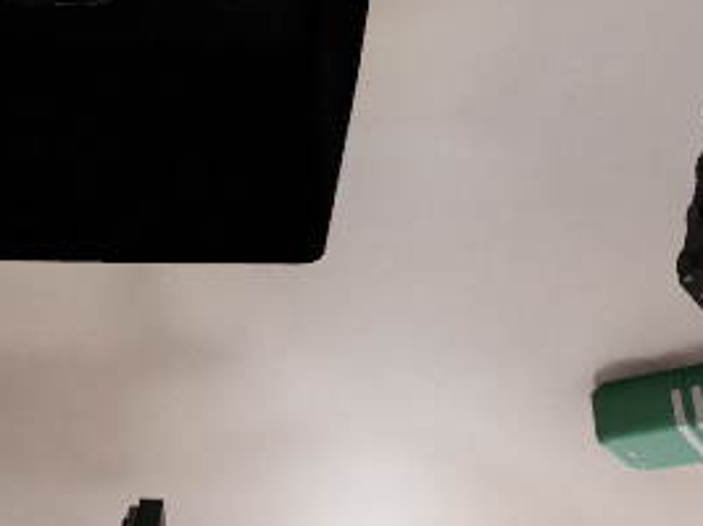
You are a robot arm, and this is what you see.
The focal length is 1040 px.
1. how much farther is the surface at [538, 293] compared to the surface at [622, 30]
9.3 centimeters.
2. How far is the surface at [543, 188] from me, looking through this camera?
24.7 centimeters.
3. What is the Euclidean distance between the surface at [543, 188] and the surface at [185, 369]?
14.4 centimeters.
4. How far does the camera sit from the surface at [617, 143]?
23.2 centimeters.
5. What's the as-the-crow-flies distance from the surface at [622, 30] to the surface at [617, 143]?
3.7 centimeters.
6. Do you think the surface at [185, 369] or the surface at [498, 61] is closer to the camera?
The surface at [498, 61].
7. Does the gap between the lens and the surface at [596, 114] exceed 40 centimeters?
No.
